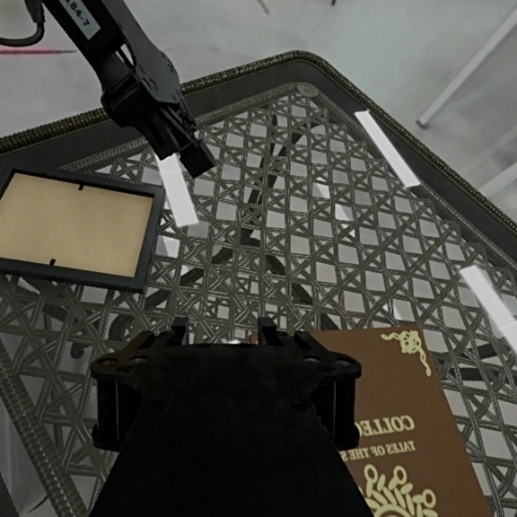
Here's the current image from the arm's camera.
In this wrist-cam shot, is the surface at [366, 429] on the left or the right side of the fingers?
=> Right for the surface at [366, 429].
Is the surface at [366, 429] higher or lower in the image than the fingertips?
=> The surface at [366, 429] is lower in the image.
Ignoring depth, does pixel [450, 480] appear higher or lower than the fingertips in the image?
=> In the image, pixel [450, 480] appears lower than the fingertips.
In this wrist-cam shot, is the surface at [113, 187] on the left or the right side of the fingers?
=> Left for the surface at [113, 187].
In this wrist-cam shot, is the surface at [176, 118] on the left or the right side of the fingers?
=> Left for the surface at [176, 118].
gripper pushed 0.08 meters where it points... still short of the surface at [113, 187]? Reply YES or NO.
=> YES
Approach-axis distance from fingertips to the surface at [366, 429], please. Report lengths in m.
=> Still 0.032 meters.
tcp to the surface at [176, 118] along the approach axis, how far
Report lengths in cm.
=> I'd say 2.0 centimeters.
